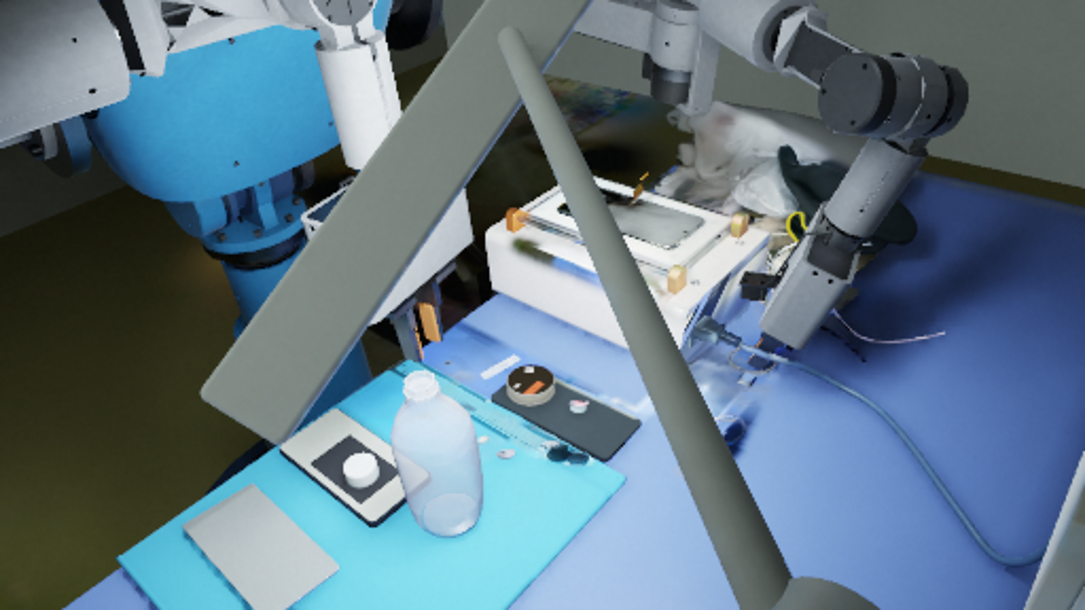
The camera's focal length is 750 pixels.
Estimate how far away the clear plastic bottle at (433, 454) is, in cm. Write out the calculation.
True span: about 6.7 cm
Edge pixels: (394, 462), (478, 445)
Span in pixels = sqrt((478 - 394)^2 + (462 - 445)^2) = 86 px
Depth = focal length * true span / span in pixels = 750 * 6.7 / 86 = 58.4 cm
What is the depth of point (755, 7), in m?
0.670
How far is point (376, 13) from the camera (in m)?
0.698
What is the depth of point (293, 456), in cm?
72.3
